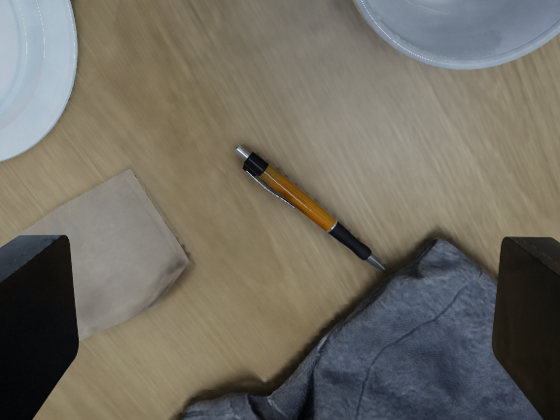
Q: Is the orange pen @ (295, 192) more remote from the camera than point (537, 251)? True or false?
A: True.
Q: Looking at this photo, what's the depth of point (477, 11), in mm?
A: Its depth is about 308 mm.
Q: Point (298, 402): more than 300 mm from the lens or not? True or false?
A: True.
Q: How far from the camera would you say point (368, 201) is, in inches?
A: The depth is 14.8 in.
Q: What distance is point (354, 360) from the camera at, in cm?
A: 39.8 cm from the camera.
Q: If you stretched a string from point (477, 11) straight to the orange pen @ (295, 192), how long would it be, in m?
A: 0.157 m
